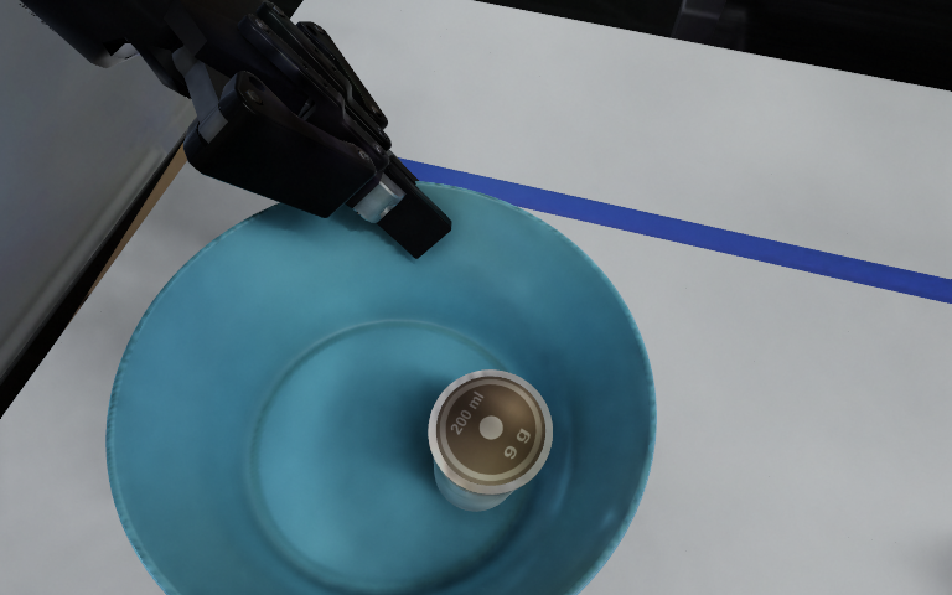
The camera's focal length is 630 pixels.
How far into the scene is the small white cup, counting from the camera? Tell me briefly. Depth: 220 millimetres.
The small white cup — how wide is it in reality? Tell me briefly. Something like 43 millimetres.
